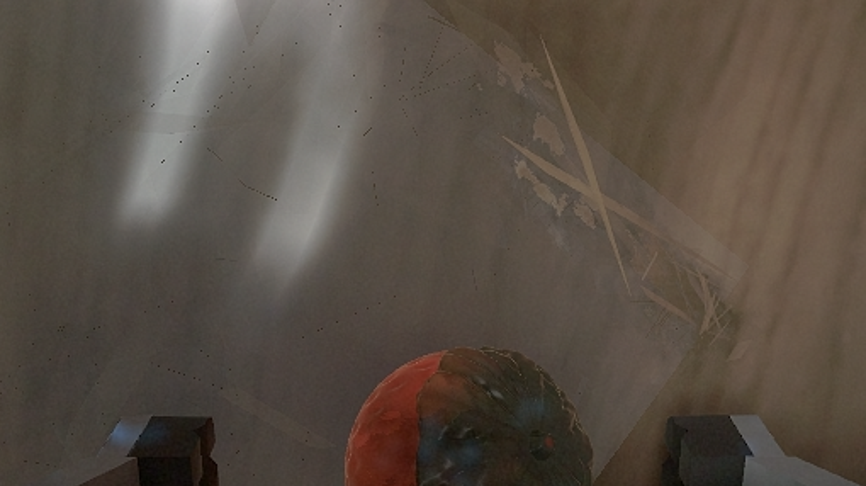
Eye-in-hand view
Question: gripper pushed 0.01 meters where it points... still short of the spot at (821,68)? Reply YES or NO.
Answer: YES.

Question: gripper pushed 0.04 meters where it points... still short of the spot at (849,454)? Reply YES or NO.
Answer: NO.

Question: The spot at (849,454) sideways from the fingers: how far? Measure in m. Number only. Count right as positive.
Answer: 0.081

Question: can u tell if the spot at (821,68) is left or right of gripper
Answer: right

